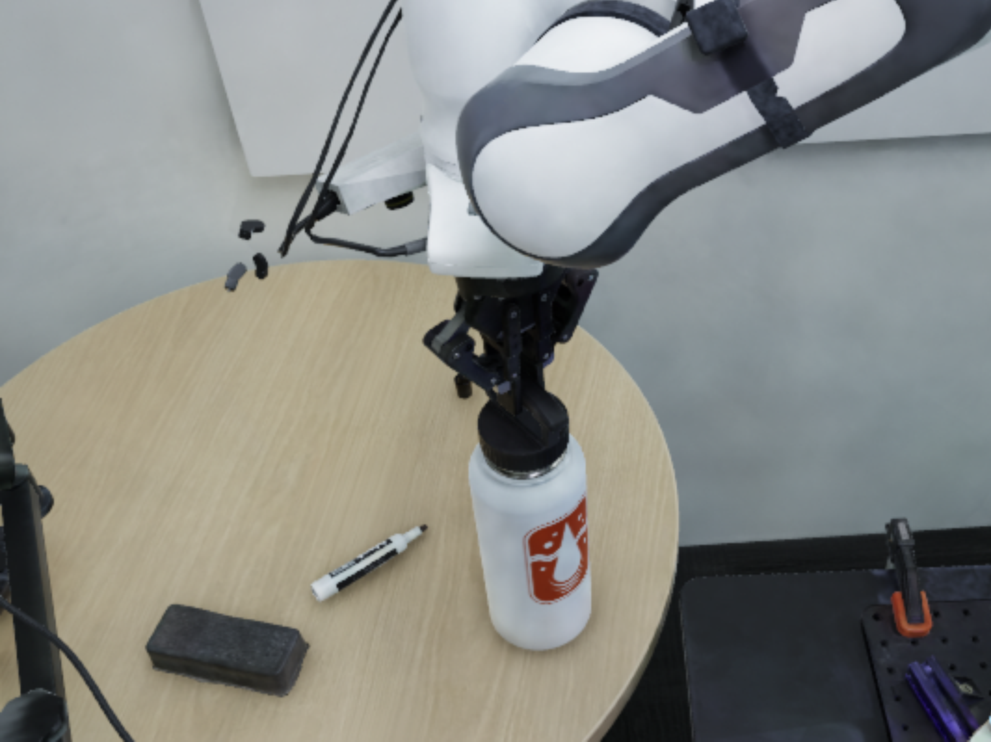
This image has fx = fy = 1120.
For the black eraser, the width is 0.055m.
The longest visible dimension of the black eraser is 0.129m.
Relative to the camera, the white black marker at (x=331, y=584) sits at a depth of 1.007m.
